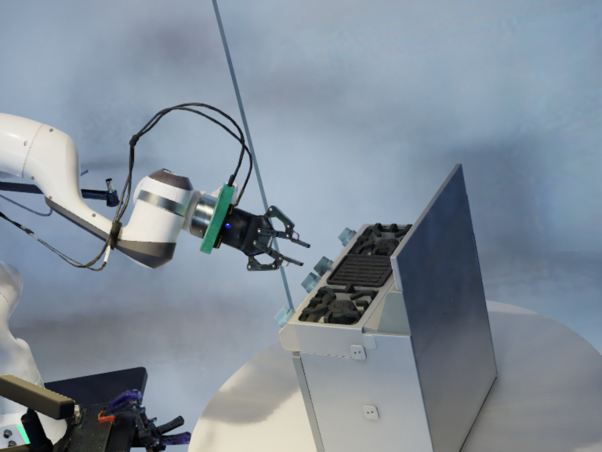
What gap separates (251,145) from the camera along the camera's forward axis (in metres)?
2.95

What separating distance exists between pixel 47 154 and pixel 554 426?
3.662 ft

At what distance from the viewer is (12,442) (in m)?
2.38

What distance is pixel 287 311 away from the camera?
2117mm

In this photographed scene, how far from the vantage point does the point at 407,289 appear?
195.9 centimetres

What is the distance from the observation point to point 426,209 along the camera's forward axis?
204.5 centimetres

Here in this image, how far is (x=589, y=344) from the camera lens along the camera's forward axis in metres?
2.44

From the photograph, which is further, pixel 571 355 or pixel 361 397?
pixel 571 355

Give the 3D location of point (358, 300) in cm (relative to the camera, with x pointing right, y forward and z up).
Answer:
(11.0, 214.9, -14.2)

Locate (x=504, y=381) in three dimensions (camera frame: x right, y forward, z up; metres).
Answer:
(0.433, 2.394, -0.331)

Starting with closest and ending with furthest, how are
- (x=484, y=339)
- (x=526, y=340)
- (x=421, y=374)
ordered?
1. (x=421, y=374)
2. (x=484, y=339)
3. (x=526, y=340)

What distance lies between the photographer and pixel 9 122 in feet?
6.81

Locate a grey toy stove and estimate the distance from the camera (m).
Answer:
(405,390), 2.044 m

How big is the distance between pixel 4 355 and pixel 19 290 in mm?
142

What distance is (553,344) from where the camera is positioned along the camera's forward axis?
8.107 ft

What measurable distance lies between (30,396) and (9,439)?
2.121ft

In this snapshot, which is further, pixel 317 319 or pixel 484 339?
pixel 484 339

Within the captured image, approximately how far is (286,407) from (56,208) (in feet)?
2.36
